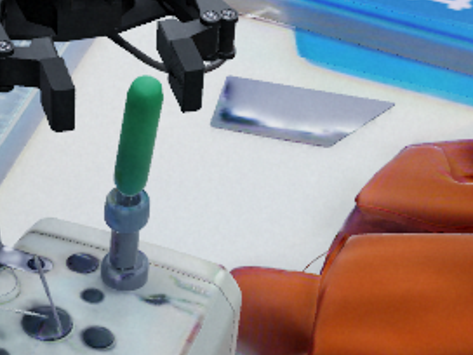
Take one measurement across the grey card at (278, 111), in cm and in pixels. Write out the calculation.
Actual size ≈ 8.3 cm
Opposite edges: (217, 101), (363, 125)
Size in the image = √((363 − 217)² + (125 − 101)²) = 148 px
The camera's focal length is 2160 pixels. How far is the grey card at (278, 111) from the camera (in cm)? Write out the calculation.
Distance = focal length × actual size ÷ size in the image = 2160 × 8.3 ÷ 148 = 121.1 cm
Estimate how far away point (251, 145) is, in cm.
120.1
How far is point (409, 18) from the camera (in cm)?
131.3
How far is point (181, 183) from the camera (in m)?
1.170
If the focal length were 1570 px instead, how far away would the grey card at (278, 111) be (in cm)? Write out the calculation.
Distance = focal length × actual size ÷ size in the image = 1570 × 8.3 ÷ 148 = 88.0 cm
